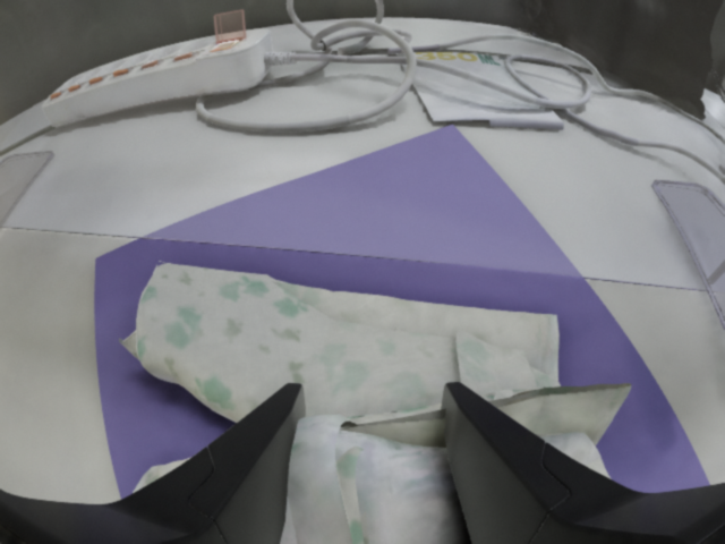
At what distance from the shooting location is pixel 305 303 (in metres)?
0.149

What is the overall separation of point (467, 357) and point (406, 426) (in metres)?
0.054

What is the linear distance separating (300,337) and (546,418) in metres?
0.092

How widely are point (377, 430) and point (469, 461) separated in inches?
1.02

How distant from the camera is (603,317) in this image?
0.152 m

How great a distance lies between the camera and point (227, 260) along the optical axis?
0.563 ft

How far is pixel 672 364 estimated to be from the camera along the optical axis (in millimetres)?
135

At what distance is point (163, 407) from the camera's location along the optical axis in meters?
0.128

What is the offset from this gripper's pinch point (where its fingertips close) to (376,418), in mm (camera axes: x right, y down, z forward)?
(3, 7, 2)

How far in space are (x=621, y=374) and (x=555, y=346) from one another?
0.155 ft

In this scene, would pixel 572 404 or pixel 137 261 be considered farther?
pixel 137 261

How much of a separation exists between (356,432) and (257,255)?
0.385 ft

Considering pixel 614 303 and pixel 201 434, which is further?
pixel 614 303

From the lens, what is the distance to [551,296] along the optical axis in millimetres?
159

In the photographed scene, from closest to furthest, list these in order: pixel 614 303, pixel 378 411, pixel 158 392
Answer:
pixel 378 411 < pixel 158 392 < pixel 614 303

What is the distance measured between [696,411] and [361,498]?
198 mm

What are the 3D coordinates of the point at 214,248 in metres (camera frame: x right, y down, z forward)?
(-0.081, -0.013, 0.176)

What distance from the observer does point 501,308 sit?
6.14 inches

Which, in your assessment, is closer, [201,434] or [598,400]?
[598,400]

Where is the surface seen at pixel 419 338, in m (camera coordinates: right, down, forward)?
(0.024, 0.027, 0.139)

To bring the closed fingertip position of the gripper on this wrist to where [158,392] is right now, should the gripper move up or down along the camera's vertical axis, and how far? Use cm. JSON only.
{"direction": "down", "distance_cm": 2.0}

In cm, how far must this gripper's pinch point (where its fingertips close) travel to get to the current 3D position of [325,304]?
6.7

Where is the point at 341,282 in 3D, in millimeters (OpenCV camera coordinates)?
(-10, 5, 164)

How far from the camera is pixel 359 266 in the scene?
169 mm

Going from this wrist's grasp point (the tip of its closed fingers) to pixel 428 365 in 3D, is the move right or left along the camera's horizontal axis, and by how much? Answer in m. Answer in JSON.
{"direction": "right", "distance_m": 0.024}

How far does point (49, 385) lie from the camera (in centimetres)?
12.7

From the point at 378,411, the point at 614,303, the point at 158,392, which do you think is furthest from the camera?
the point at 614,303
